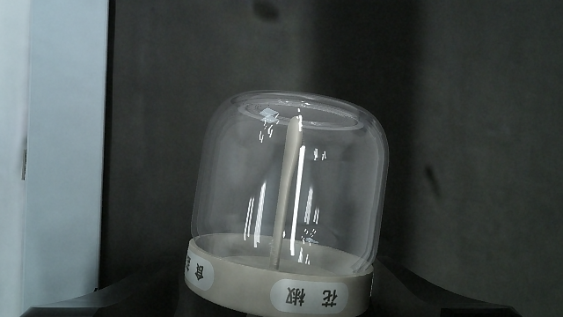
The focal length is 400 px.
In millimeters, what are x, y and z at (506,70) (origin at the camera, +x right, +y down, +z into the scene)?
(172, -68, 303)

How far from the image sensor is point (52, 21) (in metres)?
0.159

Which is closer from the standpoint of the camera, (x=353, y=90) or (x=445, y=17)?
(x=353, y=90)

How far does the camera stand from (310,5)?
0.224m

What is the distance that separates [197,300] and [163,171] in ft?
0.220

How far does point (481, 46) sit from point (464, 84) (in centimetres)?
3.4

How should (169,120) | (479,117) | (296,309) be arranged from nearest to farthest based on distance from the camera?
1. (296,309)
2. (169,120)
3. (479,117)

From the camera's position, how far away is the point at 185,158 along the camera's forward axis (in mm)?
194

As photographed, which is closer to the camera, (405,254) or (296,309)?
(296,309)

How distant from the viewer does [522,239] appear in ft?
1.036

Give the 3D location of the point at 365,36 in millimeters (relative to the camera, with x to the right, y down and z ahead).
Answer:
(51, -75, 242)

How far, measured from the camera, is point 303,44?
223 mm

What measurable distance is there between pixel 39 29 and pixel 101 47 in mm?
23

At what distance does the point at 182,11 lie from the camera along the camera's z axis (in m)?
0.192

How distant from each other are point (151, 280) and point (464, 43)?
25.8 cm

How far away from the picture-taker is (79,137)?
16.4 centimetres

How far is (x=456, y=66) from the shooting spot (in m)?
0.279
